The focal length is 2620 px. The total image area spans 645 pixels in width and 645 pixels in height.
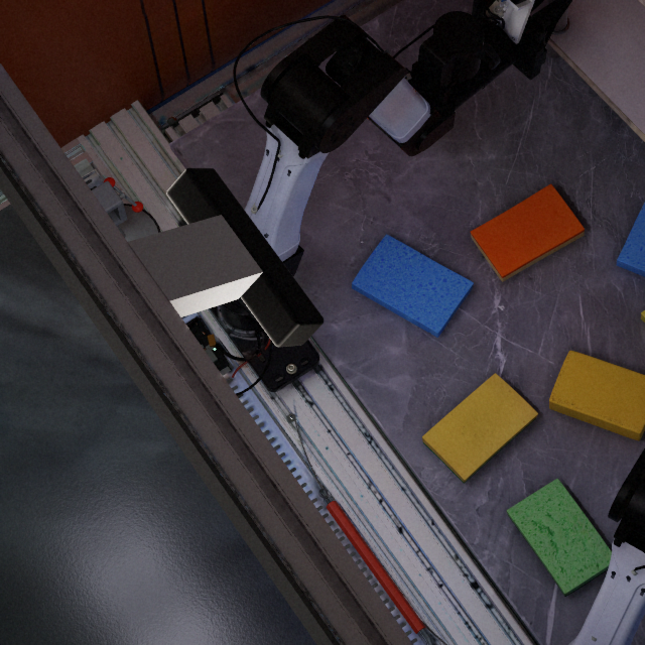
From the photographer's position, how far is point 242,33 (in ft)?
10.389

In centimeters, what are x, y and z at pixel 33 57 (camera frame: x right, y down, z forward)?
(-32.2, -29.5, 292.3)

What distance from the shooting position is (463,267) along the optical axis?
3.040 m

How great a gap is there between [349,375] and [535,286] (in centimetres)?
24.1

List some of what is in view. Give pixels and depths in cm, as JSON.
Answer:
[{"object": "yellow cleaning sponge", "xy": [598, 385], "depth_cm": 294.7}, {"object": "orange cleaning sponge", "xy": [542, 238], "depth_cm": 302.8}, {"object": "red rod", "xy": [358, 543], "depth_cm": 289.7}, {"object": "blue cleaning sponge", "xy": [428, 295], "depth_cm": 301.3}, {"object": "green cleaning sponge", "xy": [549, 511], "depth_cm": 290.0}]

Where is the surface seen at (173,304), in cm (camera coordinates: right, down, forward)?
(-11.3, -1.3, 198.5)

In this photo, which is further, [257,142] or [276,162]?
[257,142]

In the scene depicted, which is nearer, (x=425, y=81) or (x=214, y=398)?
(x=214, y=398)

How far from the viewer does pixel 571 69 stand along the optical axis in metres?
3.135

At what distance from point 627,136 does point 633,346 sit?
0.268 meters

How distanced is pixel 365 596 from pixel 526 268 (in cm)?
120.6

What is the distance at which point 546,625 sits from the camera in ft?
9.415

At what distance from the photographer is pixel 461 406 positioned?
295.2cm

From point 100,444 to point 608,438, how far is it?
0.575 metres

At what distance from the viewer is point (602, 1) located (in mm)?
3095

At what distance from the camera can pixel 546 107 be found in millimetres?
3116

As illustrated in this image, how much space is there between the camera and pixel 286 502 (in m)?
1.917

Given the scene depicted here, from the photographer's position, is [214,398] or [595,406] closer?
[214,398]
